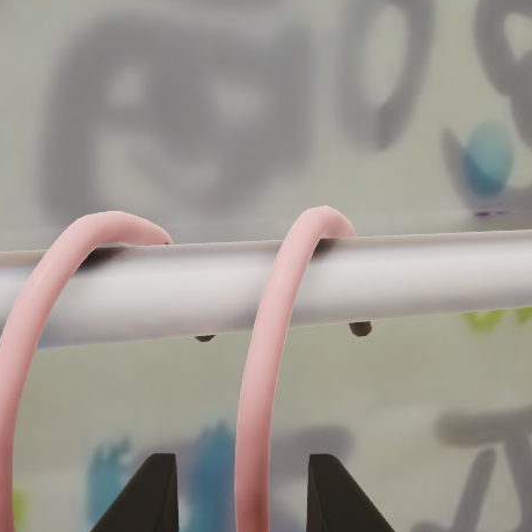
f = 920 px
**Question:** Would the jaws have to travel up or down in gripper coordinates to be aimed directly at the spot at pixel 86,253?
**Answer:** It's up in the gripper's frame.

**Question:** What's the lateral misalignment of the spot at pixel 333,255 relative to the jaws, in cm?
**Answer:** Estimate: 1.2 centimeters right.

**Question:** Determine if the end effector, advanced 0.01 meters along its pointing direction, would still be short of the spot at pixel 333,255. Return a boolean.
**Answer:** True

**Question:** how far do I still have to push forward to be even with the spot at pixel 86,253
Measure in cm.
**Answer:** About 1.0 centimeters along the axis.

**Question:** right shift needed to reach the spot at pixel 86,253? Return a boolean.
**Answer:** False

